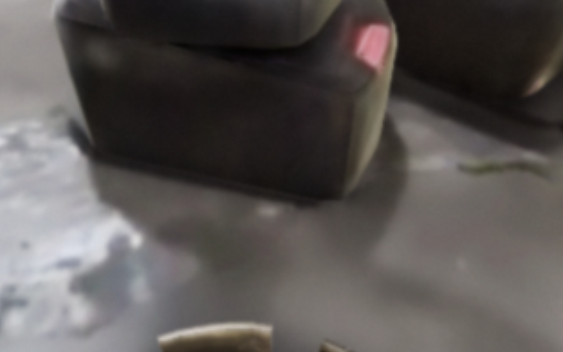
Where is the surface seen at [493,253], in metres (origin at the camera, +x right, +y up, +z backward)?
(0.083, -0.031, -0.254)

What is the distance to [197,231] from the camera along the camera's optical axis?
0.256 m

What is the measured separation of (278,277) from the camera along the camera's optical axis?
0.798 ft

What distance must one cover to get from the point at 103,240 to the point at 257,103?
0.082 metres

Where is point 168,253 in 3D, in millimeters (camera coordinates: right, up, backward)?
(-45, -31, -248)

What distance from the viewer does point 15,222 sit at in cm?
25.5

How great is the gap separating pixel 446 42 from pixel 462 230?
3.62 inches

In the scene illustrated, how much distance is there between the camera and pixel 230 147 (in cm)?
25.6

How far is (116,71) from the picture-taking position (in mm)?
238

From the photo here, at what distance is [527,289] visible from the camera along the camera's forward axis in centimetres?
24.4

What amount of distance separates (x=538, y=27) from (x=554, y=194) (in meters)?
0.070

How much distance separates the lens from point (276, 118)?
23.9 centimetres

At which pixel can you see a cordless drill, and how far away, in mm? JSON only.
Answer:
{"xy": [228, 73], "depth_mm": 228}

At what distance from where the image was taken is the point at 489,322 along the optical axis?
23.4 centimetres

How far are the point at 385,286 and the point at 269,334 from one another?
0.072 metres
